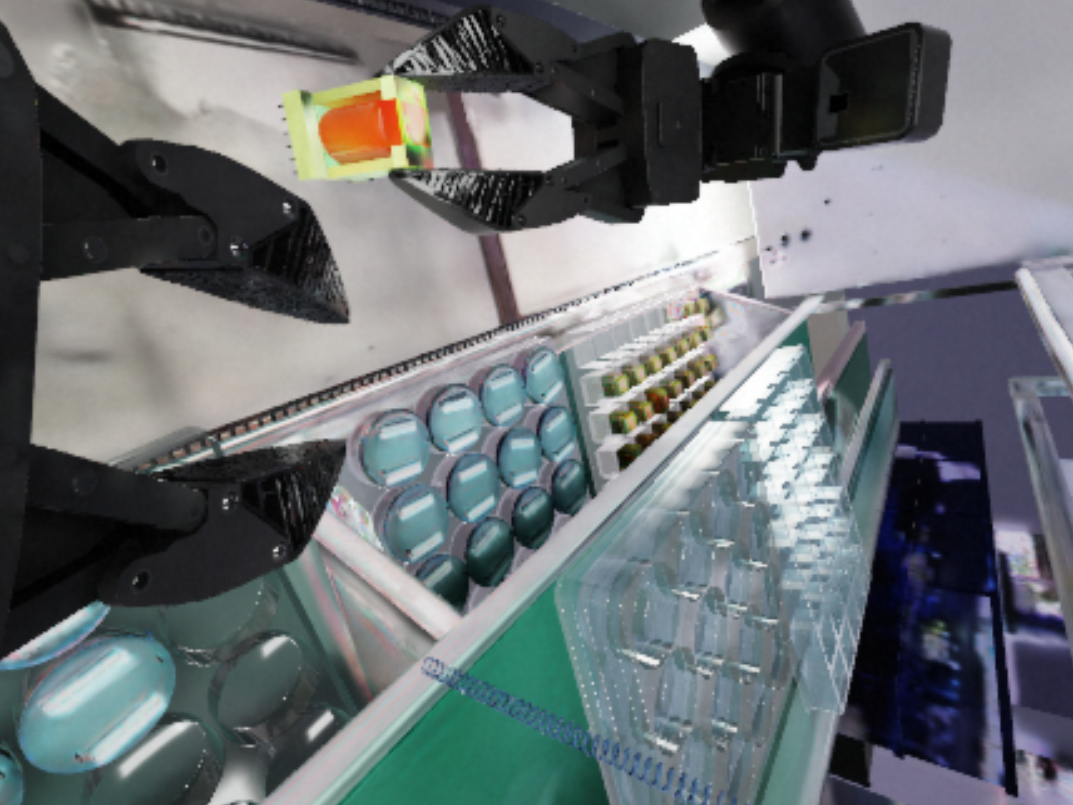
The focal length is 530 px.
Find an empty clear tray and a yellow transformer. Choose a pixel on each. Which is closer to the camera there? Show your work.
Empty clear tray: at (816, 628), depth ≈ 53.6 cm
Yellow transformer: at (379, 144), depth ≈ 20.4 cm
Comparison: 20.4 < 53.6
Answer: yellow transformer
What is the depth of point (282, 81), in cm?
50.1
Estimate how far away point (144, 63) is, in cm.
41.6
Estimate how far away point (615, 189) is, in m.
0.286
